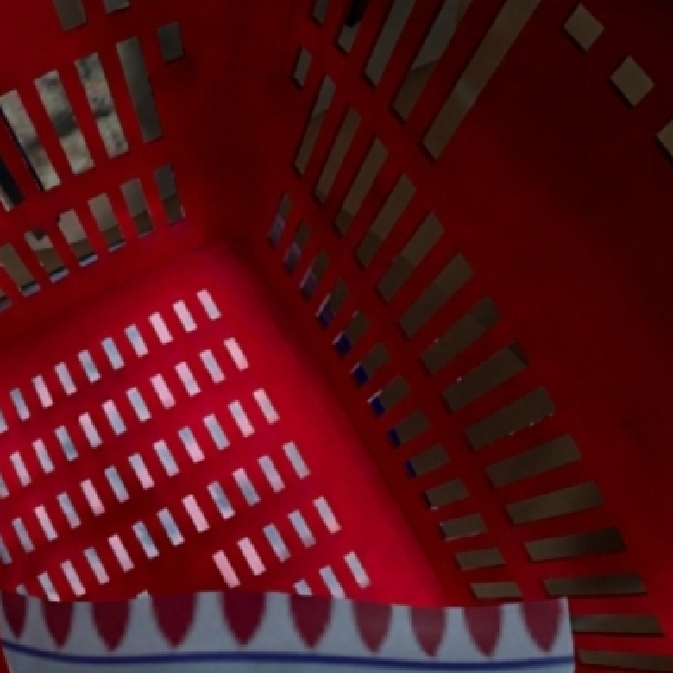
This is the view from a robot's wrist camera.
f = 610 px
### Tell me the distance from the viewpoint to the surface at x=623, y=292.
11.1 cm

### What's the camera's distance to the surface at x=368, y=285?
19.4 cm

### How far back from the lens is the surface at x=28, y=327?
23.6 cm

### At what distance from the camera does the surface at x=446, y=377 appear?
17.6 cm

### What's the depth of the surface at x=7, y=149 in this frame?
16.5 cm

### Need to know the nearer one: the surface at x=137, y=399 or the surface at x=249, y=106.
the surface at x=249, y=106

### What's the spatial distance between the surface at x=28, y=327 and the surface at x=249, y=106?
13.0 cm

